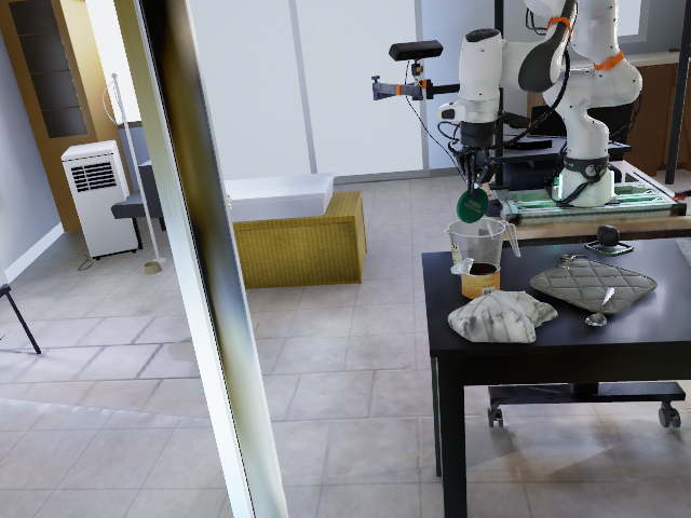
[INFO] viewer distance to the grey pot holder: 118.0 centimeters
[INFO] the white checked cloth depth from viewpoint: 108.1 centimeters
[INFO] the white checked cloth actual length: 21.4 centimeters
